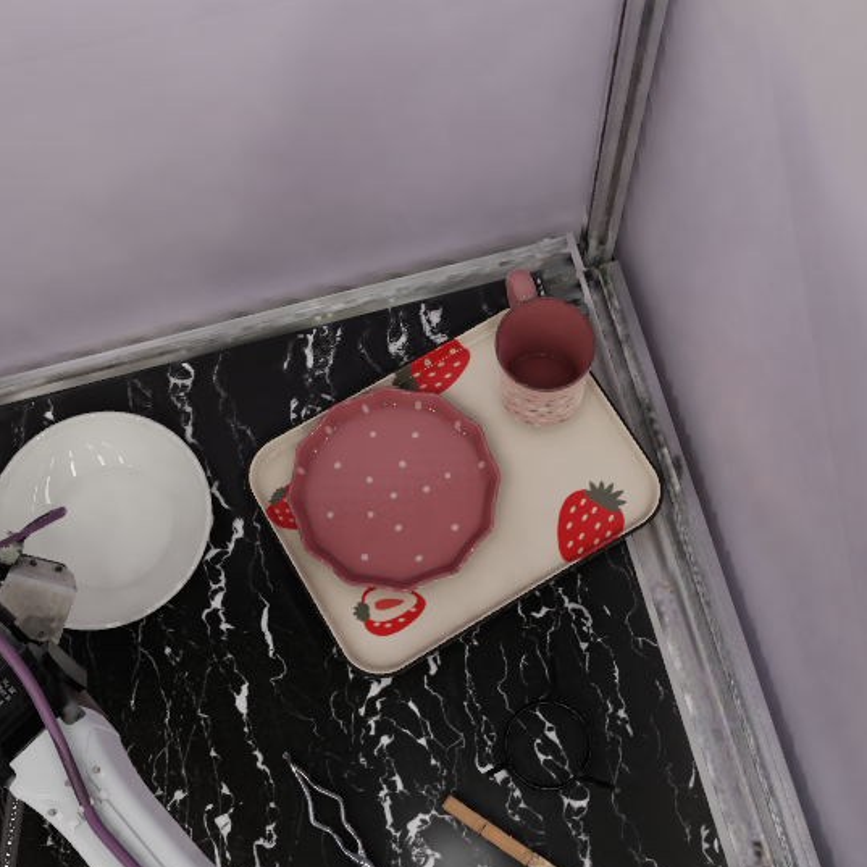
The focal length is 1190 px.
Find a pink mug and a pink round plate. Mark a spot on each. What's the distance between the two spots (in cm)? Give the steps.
Pink mug: at (533, 368), depth ≈ 117.8 cm
Pink round plate: at (372, 456), depth ≈ 115.1 cm
Offset across the image ≈ 17.9 cm
Depth offset = 117.8 − 115.1 = 2.7 cm
Total distance = √(offset across the image² + depth offset²) = √(17.9² + 2.7²) = 18.1 cm
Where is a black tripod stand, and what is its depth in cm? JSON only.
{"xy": [541, 701], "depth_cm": 109.1}
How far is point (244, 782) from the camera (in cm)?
107.7
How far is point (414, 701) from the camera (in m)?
1.097
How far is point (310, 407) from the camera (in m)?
1.177
